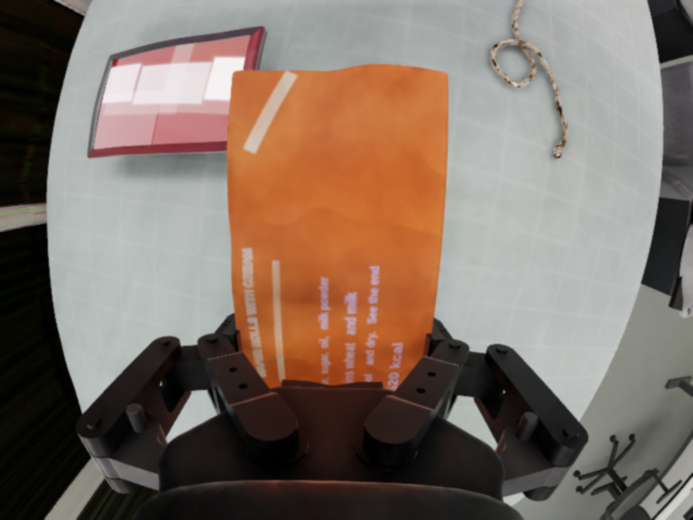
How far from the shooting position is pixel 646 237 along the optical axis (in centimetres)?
22.8

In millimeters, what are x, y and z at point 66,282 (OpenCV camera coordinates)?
(-320, 25, 238)

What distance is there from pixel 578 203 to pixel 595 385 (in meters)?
0.241

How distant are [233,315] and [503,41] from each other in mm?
286

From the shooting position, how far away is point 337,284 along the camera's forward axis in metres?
0.113

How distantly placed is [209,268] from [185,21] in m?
0.230

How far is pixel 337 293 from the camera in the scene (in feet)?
0.375

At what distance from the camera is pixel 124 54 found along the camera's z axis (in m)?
0.148

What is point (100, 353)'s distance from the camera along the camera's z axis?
25.7 cm

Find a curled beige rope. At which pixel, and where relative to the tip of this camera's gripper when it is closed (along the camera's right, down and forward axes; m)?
(558, 155), offset (0.189, -0.122, 0.051)

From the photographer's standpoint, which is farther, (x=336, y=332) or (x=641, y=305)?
(x=641, y=305)

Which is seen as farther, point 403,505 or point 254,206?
point 254,206

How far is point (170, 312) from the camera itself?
0.244 meters

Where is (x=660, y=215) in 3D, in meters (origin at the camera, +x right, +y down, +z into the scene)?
(0.479, -0.068, 0.277)

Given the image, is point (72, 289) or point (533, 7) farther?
point (72, 289)

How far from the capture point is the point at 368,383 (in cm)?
8.8

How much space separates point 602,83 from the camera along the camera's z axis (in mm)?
192

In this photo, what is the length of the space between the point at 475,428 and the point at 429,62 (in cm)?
35.9
